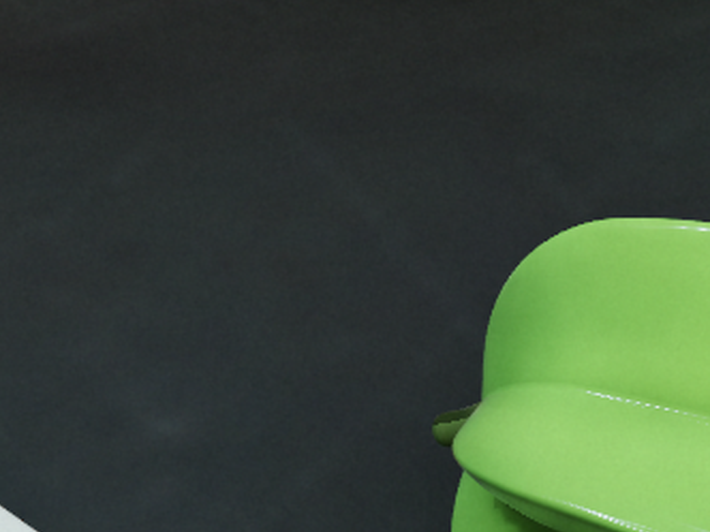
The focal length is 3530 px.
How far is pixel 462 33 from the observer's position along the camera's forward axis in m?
0.42

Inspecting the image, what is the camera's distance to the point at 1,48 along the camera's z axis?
0.42 metres

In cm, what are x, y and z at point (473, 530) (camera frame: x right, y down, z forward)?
(1.1, 2.5, 32.6)

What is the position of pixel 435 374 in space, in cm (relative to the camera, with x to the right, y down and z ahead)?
(0.8, 1.1, 37.2)

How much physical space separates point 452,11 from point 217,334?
0.07 m

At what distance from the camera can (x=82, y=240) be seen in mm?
390

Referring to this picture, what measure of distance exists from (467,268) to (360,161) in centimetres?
2.3

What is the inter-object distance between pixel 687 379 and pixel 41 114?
0.12 meters

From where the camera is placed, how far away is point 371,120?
1.335 feet

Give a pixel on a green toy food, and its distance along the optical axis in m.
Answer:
[595, 443], 0.309 m

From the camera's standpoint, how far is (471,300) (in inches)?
15.01

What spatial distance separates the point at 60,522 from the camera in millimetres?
354

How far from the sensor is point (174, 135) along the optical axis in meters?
0.41

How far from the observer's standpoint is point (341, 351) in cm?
37.5
